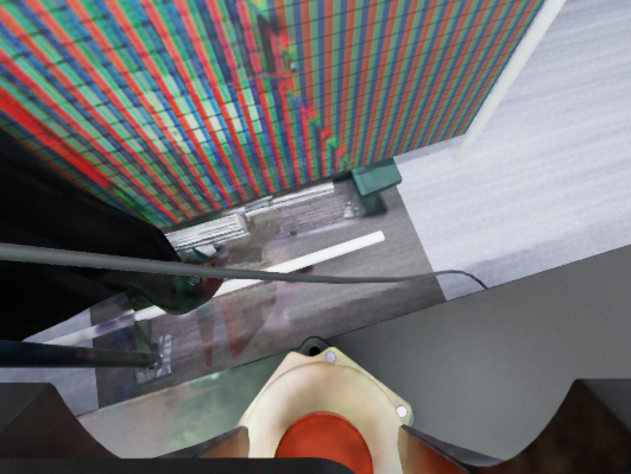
If I'm looking through this camera, how far away is the point at (x=128, y=159)?
Answer: I'd say 74.0 cm.
What distance is there between the point at (x=434, y=335) and the point at (x=109, y=190)?
Answer: Around 79.1 cm, point to point.
Would you say the point at (x=105, y=65) or the point at (x=529, y=283) is farther from the camera?
Answer: The more distant is the point at (x=105, y=65).
Please tell me the depth of the point at (x=434, y=335) as seen from the camera.
Answer: Depth: 24.1 cm.
Work out how far the point at (x=105, y=65) is from the point at (x=128, y=159).
Answer: 23.0 cm or so.
What's the z-distance of the point at (x=491, y=36) from the camera?
Answer: 75.6 cm.
Measured from the camera, is the point at (x=580, y=348) farther than the point at (x=109, y=190)? Return a boolean.
Answer: False
Estimate the true distance between the point at (x=529, y=283) and the point at (x=580, y=348).
Answer: Somewhere around 5.1 cm.
